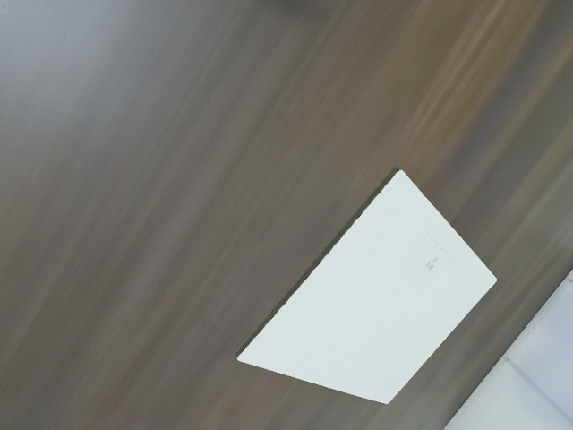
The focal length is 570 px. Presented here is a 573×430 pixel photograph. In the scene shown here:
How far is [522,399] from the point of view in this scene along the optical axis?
15.22 inches

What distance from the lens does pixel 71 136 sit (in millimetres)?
130

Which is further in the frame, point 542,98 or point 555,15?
point 542,98

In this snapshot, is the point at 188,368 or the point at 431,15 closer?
the point at 431,15

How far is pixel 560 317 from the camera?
1.256 feet

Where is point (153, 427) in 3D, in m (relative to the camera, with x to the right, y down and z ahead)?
(-0.049, 0.078, 0.209)

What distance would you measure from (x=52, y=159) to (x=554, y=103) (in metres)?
0.209

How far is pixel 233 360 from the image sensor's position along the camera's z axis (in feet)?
0.705

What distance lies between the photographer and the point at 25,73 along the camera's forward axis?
117 mm

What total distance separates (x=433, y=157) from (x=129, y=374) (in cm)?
13.4

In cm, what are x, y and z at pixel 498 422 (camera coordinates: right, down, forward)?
(14.6, 14.3, 39.3)

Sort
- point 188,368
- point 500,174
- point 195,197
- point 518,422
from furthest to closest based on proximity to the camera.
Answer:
point 518,422 > point 500,174 > point 188,368 > point 195,197

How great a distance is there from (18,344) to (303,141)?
0.098 meters

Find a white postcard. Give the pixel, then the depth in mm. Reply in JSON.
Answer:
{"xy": [331, 343], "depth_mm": 245}

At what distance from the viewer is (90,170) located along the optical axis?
5.42 inches

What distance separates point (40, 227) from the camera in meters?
0.138

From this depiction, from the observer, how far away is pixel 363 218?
208 millimetres

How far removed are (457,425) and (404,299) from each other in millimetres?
198
